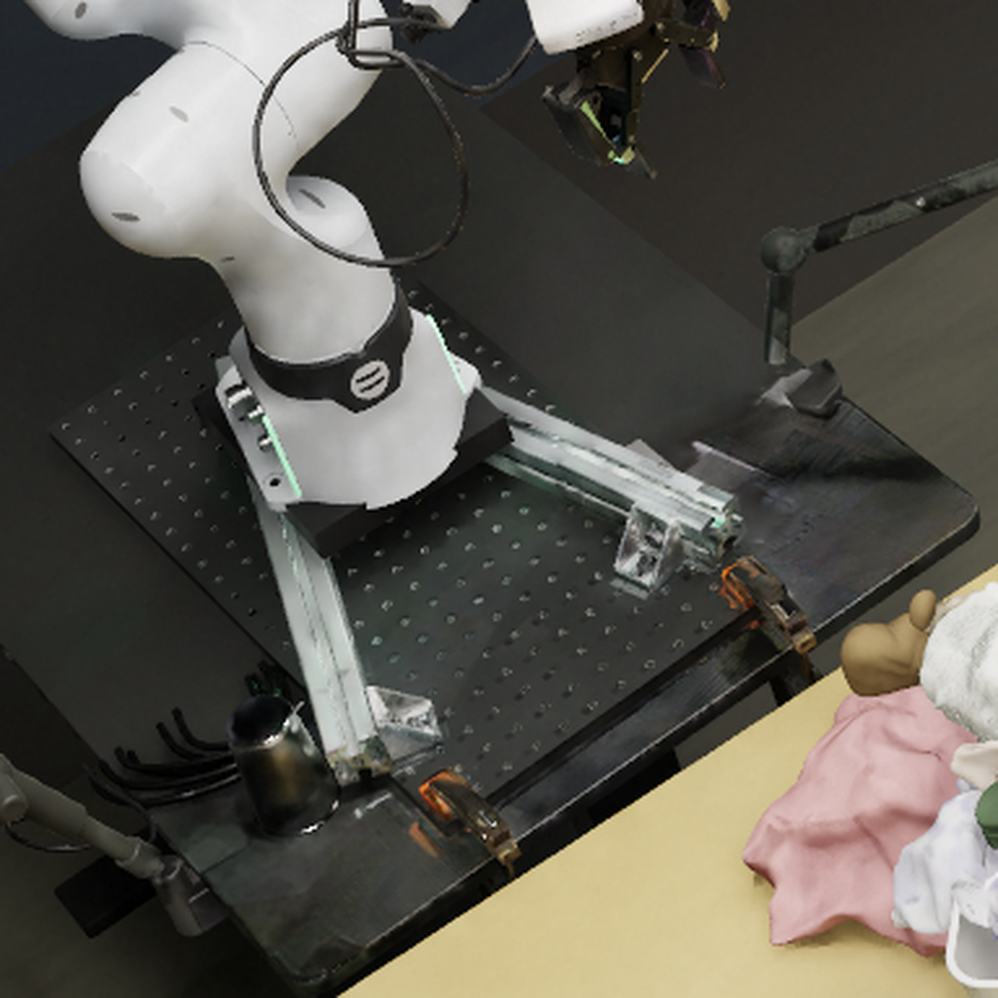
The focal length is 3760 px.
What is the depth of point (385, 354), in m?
2.699
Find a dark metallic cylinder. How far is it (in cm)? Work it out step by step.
Position in the image: (297, 799)
Opposite edges: (246, 701), (311, 831)
Apparent span = sqrt((311 - 246)**2 + (831 - 701)**2) = 145 px
Real span ~ 10.6 cm
Depth = focal length * real span / apparent span = 3760 * 10.6 / 145 = 274.9 cm
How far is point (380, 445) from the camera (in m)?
2.739
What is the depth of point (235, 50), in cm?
253.8
